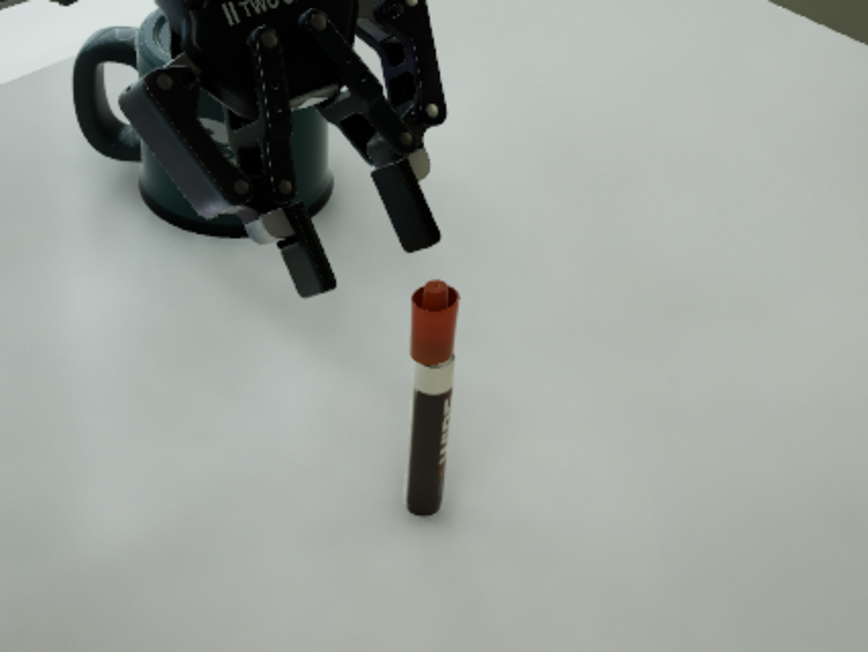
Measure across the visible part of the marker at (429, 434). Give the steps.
Real size: about 1.7 cm
Edge pixels: (407, 432), (448, 436)
Size in the image = sqrt((448 - 407)^2 + (436 - 432)^2) = 41 px
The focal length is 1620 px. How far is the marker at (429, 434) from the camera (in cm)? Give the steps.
Depth = focal length * real size / size in the image = 1620 * 1.7 / 41 = 67.2 cm
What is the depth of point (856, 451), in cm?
76.5
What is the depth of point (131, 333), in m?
0.785
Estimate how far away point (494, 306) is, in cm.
82.6
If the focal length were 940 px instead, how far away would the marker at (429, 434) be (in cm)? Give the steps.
Depth = focal length * real size / size in the image = 940 * 1.7 / 41 = 39.0 cm
